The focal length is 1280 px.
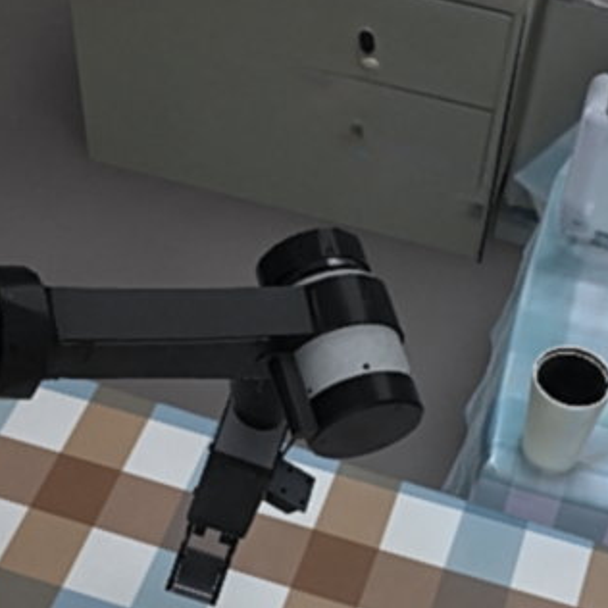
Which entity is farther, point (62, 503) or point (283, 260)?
point (62, 503)

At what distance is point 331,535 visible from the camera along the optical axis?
46.29 inches

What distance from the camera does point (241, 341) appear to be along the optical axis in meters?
0.59

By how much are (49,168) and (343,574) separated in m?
1.19

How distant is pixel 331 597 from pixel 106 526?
217 millimetres

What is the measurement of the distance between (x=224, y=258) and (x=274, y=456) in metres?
1.27

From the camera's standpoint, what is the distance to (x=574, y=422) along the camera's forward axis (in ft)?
4.08

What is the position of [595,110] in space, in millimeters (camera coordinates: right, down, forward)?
(326, -217, 1423)

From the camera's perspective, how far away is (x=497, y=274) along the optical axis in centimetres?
201.7

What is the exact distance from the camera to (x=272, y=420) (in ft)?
2.45

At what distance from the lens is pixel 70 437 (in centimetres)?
124.1

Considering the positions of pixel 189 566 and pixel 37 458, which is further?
pixel 37 458

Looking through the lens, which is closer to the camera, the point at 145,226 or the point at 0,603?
the point at 0,603

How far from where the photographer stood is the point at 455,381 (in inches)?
73.51

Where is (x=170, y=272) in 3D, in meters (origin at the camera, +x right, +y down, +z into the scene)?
(-0.206, -0.049, 1.994)

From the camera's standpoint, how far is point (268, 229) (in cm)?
206.4

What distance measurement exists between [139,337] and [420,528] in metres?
0.67
